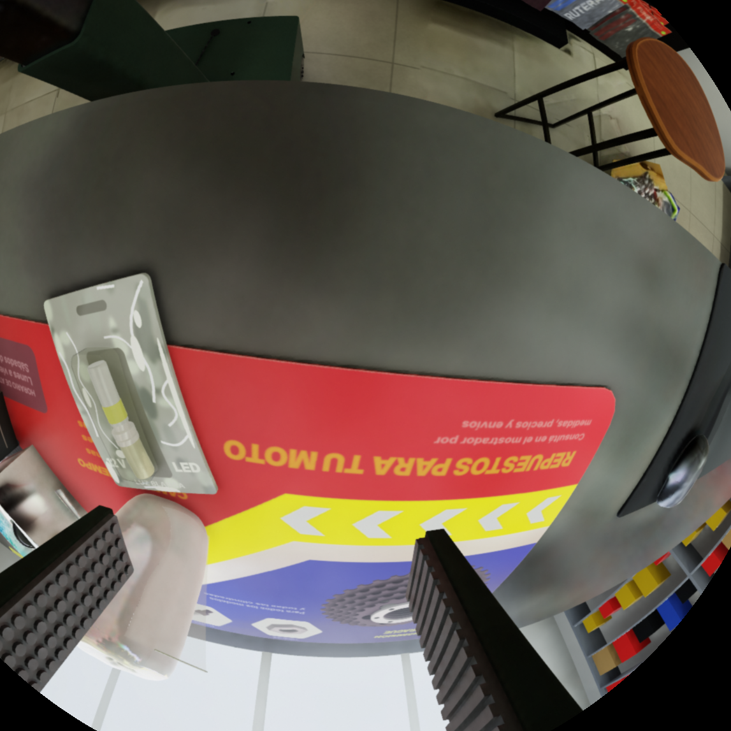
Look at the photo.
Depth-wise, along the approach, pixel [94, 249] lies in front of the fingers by 59 mm.
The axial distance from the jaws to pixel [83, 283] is 64 mm.
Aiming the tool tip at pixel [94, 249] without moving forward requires 101 mm to the left and 101 mm up.
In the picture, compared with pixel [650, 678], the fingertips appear higher.
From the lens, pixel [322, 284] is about 136 mm away.
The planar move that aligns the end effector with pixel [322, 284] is 16 mm to the right and 79 mm up.
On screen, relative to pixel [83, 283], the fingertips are lower.
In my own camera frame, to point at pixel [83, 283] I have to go up.
